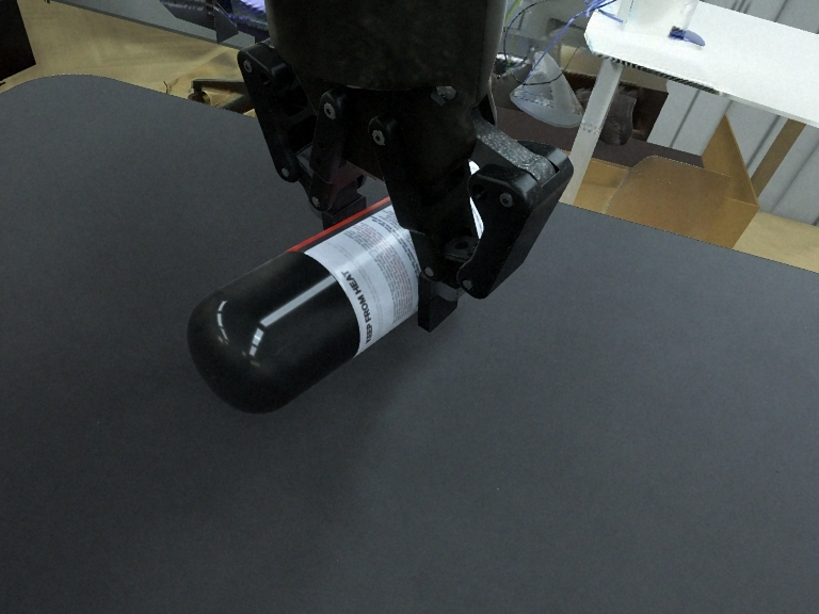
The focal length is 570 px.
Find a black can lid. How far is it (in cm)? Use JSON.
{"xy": [259, 367], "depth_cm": 19.6}
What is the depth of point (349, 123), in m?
0.207
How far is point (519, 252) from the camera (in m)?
0.203
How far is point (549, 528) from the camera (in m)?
0.253
